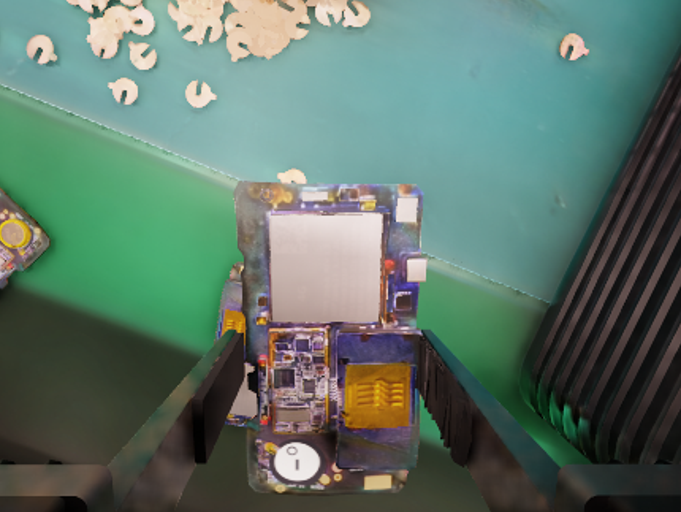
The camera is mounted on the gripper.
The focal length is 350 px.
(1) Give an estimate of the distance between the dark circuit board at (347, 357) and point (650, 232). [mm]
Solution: 210mm
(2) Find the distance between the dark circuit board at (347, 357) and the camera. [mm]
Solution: 134mm
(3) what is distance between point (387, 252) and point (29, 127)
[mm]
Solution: 283mm
